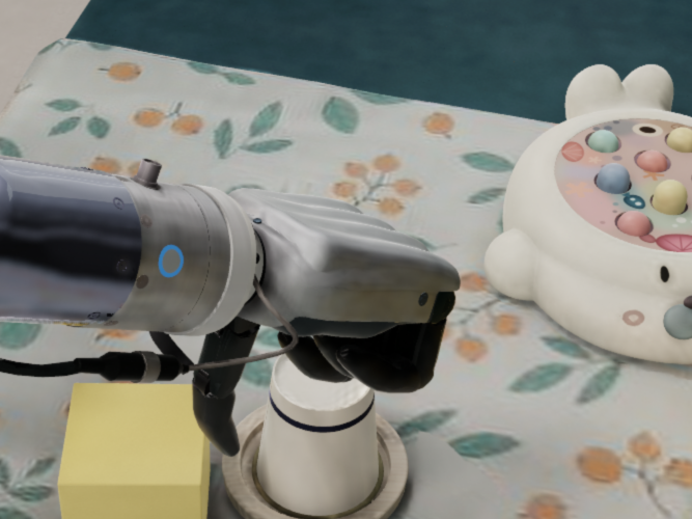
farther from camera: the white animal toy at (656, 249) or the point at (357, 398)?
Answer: the white animal toy at (656, 249)
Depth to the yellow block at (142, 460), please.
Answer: approximately 73.6 centimetres
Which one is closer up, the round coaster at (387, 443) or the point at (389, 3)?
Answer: the round coaster at (387, 443)
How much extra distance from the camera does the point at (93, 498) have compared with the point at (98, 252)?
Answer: approximately 22.9 centimetres
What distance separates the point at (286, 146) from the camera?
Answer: approximately 105.6 centimetres
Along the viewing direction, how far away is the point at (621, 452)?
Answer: approximately 84.8 centimetres
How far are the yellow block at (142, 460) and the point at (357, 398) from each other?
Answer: approximately 11.4 centimetres
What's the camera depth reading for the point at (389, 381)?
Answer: approximately 63.6 centimetres
